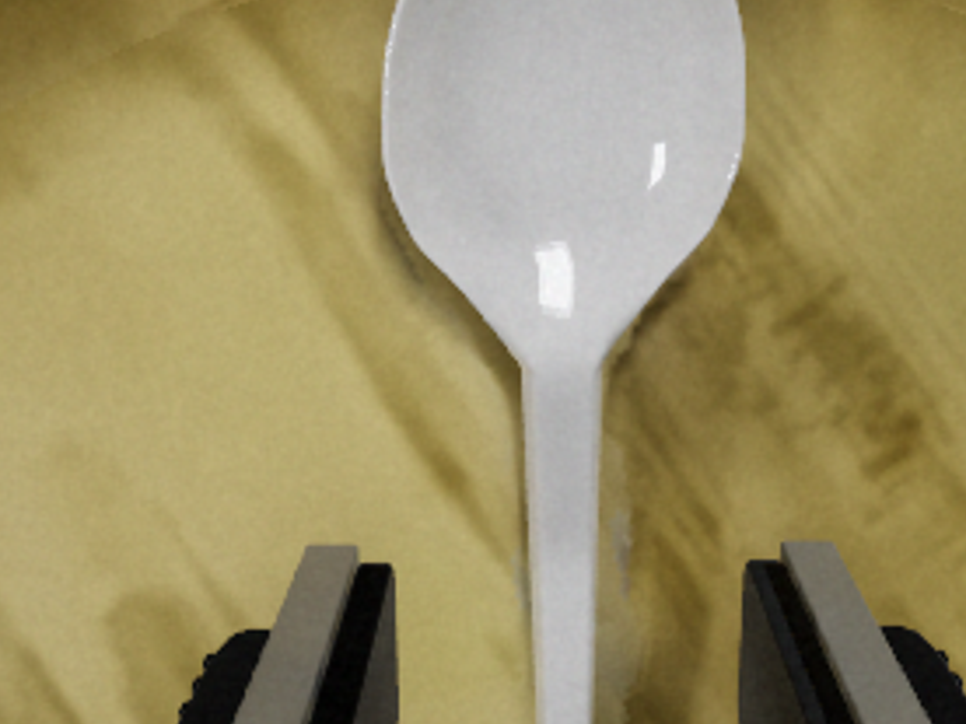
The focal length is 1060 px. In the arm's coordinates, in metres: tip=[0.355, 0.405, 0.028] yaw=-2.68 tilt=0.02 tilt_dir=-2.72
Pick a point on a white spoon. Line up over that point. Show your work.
White spoon: at (575, 113)
Going straight down, the gripper lands at: (561, 535)
Gap right in the image ≈ 0.002 m
Gap up in the image ≈ 0.049 m
Image right, in the arm's axes = (cos(yaw), sin(yaw)) = (cos(-2.68), sin(-2.68)) = (-0.895, -0.445)
Image up, in the arm's axes = (-sin(yaw), cos(yaw)) = (0.445, -0.895)
Move = gap right · image right + gap up · image up = 0.002 · (-0.895, -0.445) + 0.049 · (0.445, -0.895) = (0.020, -0.045) m
New position = tip + move = (0.355, 0.405) + (0.020, -0.045) = (0.375, 0.360) m
Length of the move = √(0.020² + (-0.045)²) = 0.049 m
Lined up before moving (within 0.02 m)? 0.049 ≥ 0.02, so no
